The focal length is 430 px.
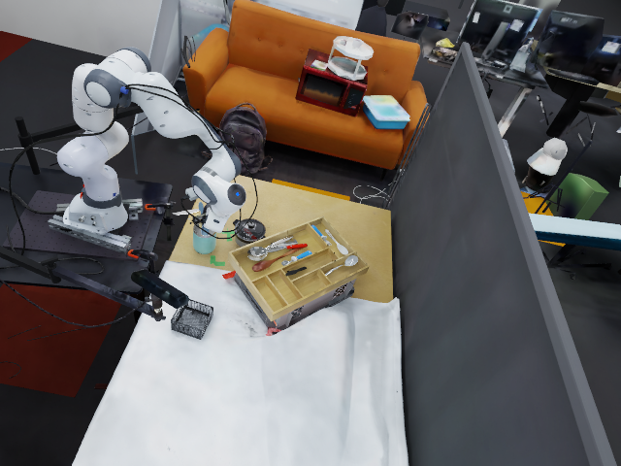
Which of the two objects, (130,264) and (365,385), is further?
(130,264)

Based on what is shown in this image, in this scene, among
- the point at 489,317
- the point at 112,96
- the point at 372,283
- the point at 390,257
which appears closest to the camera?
the point at 489,317

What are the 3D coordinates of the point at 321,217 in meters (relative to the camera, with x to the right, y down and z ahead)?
(0.046, -0.062, 1.783)

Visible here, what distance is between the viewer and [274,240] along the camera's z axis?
1.680 metres

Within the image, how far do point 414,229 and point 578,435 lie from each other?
1.150 m

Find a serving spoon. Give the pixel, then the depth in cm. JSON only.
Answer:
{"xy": [256, 253], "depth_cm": 161.4}

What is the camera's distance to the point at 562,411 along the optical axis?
0.732 m

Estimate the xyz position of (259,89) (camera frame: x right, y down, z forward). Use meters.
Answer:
(-0.385, -1.082, 3.272)

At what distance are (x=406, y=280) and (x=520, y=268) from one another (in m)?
0.805

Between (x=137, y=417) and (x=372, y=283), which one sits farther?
(x=372, y=283)

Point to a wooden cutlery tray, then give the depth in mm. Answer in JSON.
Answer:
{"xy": [297, 290], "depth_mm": 1507}

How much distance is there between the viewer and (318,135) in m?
3.153

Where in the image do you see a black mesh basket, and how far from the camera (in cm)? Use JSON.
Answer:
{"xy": [177, 319], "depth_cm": 150.8}

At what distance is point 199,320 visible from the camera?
1527 millimetres

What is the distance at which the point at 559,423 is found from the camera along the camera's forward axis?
0.732 m

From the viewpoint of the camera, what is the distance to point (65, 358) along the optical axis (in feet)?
6.752

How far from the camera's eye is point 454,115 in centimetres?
162.0

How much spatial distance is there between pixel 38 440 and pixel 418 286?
169.1cm

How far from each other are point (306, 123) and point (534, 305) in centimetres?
249.0

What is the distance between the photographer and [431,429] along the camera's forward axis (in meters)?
1.209
